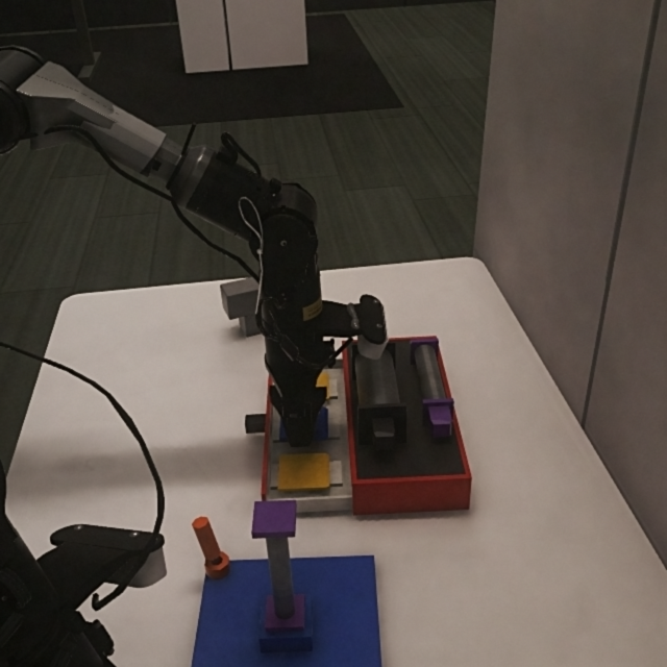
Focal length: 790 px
distance camera the spot at pixel <252, 391> Around 909 mm.
Identify the one closer to the camera: the dark grey column at <383, 393> or the pin at <199, 523>. Should be the pin.
Does the gap between the lens and the yellow blue square tile at <299, 475> exceed 400 mm? Yes.
So how far away from us is the grey purple-ended rod at <434, 397> in this picture? I'd estimate 777 mm.
Is the long purple-ended rod at <278, 525> farther from the camera than the spot at pixel <206, 494>? No.
From the camera, how far is the spot at pixel <278, 226>? It's 663 mm away.
From the camera, how far is the spot at pixel <568, 391>? Roughly 864 mm from the viewpoint.
Depth reading at the spot at pixel <643, 32>? Roughly 620 mm from the viewpoint.
